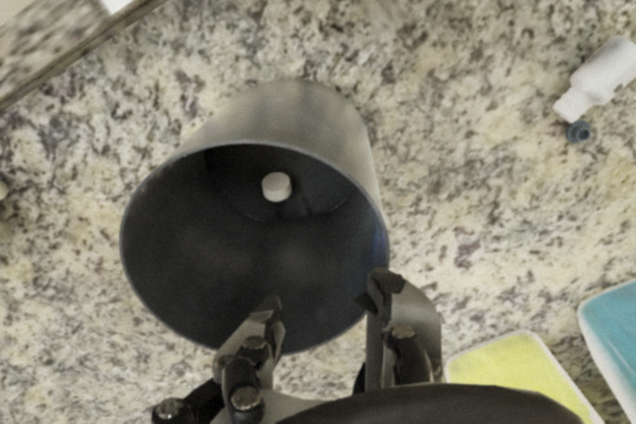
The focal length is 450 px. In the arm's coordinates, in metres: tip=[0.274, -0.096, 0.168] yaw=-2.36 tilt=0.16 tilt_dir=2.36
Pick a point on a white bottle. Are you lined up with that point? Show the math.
White bottle: pixel (618, 60)
Spot straight below the gripper: (320, 165)
Offset right in the image ≈ 0.205 m
Offset up in the image ≈ 0.089 m
Image right, in the arm's axes = (cos(yaw), sin(yaw)) = (cos(-2.36), sin(-2.36)) = (-0.710, -0.704)
Image up, in the arm's axes = (-sin(yaw), cos(yaw)) = (0.704, -0.710)
Move = offset right × image right + offset up × image up = 0.205 × (-0.710, -0.704) + 0.089 × (0.704, -0.710) = (-0.083, -0.208) m
New position = tip + move = (0.274, -0.096) + (-0.083, -0.208) = (0.191, -0.304) m
Distance to move = √((-0.083)² + (-0.208)²) = 0.224 m
Lined up (within 0.02 m)? 0.224 ≥ 0.02, so no
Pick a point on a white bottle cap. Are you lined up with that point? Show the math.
White bottle cap: pixel (274, 187)
Spot straight below the gripper: (320, 165)
Offset right in the image ≈ -0.037 m
Offset up in the image ≈ -0.010 m
Image right, in the arm's axes = (cos(yaw), sin(yaw)) = (cos(-2.36), sin(-2.36)) = (-0.710, -0.704)
Image up, in the arm's axes = (-sin(yaw), cos(yaw)) = (0.704, -0.710)
Move = offset right × image right + offset up × image up = -0.037 × (-0.710, -0.704) + (-0.010) × (0.704, -0.710) = (0.019, 0.033) m
New position = tip + move = (0.274, -0.096) + (0.019, 0.033) = (0.293, -0.063) m
Distance to move = √(0.019² + 0.033²) = 0.038 m
Lined up (within 0.02 m)? 0.038 ≥ 0.02, so no
